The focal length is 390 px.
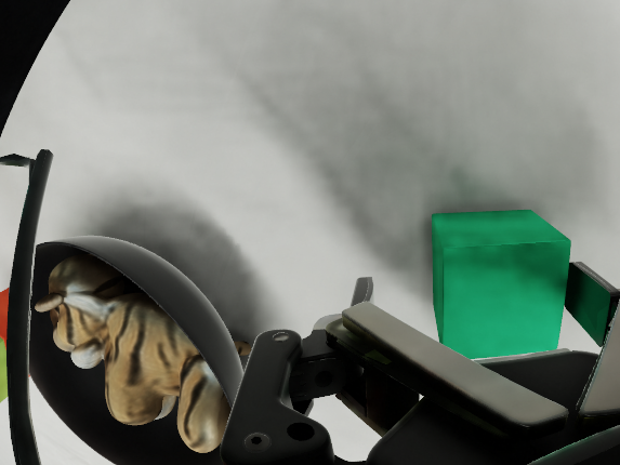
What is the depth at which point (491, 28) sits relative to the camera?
0.506 feet

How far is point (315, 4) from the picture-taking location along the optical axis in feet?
0.560

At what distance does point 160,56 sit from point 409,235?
17.2cm

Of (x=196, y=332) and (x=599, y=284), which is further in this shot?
(x=196, y=332)

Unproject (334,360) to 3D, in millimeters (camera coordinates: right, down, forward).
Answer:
(6, 38, 112)

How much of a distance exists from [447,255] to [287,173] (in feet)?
0.315

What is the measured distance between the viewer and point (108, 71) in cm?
20.7

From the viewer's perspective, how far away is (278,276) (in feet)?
0.718

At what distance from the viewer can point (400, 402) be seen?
9.7 centimetres

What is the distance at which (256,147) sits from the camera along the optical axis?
19.9 centimetres

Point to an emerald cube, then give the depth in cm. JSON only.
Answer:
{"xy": [495, 305], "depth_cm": 14.1}

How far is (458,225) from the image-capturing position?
0.536ft

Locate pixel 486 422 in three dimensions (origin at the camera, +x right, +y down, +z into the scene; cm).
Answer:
(3.2, 3.8, 6.4)

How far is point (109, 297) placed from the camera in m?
0.198

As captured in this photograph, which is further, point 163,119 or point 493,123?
point 163,119

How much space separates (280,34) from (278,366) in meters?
0.157

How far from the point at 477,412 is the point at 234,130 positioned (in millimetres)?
176

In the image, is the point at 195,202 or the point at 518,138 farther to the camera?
the point at 195,202
